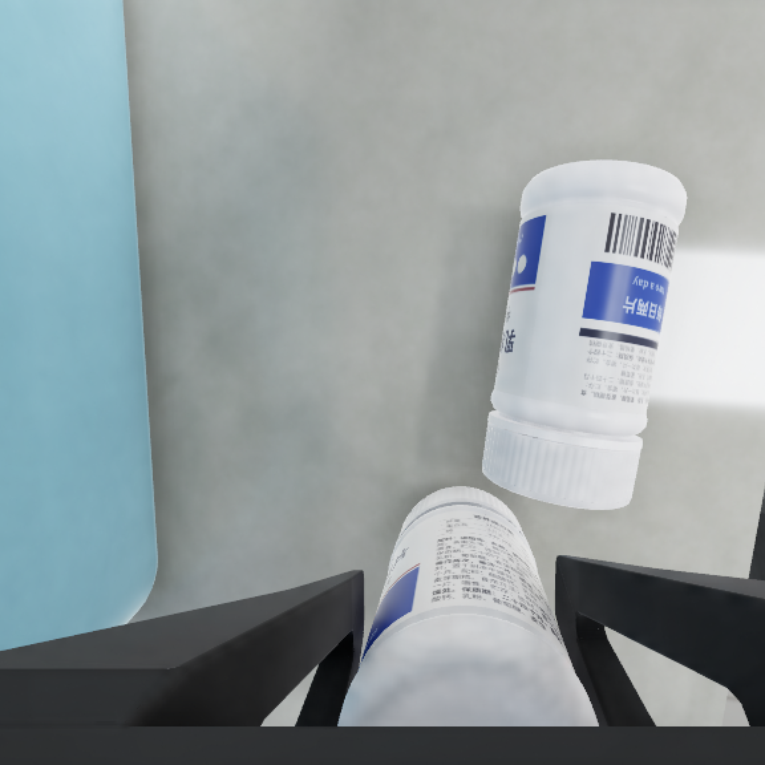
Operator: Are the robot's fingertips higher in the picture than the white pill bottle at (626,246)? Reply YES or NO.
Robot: NO
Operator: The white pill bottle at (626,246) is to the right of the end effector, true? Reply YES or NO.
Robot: YES
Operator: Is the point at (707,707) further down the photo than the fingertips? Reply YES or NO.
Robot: YES
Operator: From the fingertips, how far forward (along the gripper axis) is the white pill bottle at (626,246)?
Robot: 0.013 metres
